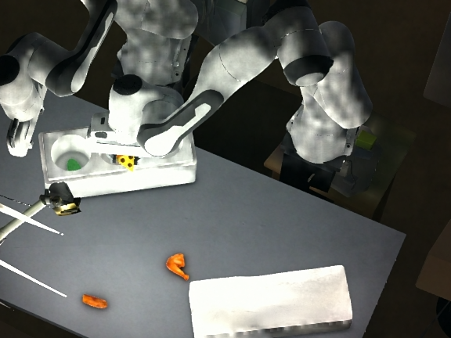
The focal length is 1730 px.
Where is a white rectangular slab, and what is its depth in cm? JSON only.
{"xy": [310, 299], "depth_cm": 436.5}
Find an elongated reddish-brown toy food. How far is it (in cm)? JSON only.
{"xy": [97, 303], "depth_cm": 442.5}
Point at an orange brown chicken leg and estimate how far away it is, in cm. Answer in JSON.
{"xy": [178, 260], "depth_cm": 447.2}
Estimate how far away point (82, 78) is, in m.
3.903
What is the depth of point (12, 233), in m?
4.523
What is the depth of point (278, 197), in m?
4.565
